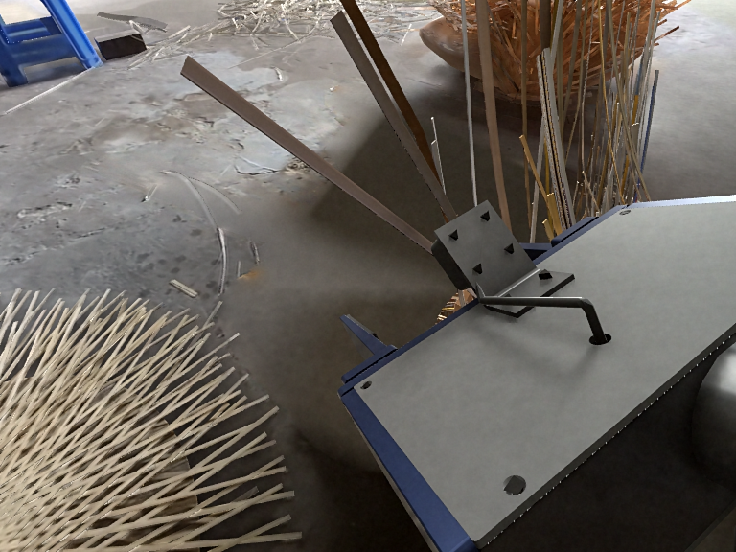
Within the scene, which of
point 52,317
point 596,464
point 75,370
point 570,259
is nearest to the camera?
point 596,464

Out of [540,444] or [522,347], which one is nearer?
[540,444]

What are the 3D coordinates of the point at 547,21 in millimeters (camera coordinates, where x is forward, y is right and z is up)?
(274, 125, 177)

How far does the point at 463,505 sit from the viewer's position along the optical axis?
0.078 meters

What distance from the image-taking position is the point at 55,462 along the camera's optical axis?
0.395 metres

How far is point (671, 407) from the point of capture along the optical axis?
0.084 meters

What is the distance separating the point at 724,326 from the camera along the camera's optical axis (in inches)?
3.48

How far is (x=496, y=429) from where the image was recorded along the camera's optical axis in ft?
0.302

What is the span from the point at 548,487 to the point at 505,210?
0.824ft

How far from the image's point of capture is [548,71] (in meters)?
0.208

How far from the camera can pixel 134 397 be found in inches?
17.88

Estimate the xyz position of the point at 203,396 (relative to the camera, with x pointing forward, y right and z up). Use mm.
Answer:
(449, -188, -138)

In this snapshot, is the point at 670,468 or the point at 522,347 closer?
the point at 670,468

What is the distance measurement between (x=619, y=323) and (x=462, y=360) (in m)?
0.045

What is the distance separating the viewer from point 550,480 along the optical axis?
7.5cm

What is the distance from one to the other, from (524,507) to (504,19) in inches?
33.18

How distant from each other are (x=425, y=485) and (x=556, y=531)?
2.6 centimetres
